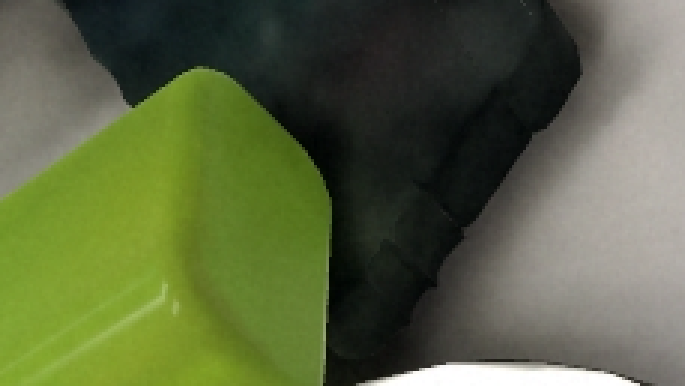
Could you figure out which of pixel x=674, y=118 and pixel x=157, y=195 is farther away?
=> pixel x=674, y=118
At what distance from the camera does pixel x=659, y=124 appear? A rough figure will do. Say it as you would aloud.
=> eleven inches
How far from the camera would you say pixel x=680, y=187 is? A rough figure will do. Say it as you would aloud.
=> ten inches
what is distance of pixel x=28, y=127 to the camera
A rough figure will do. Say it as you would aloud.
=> twelve inches
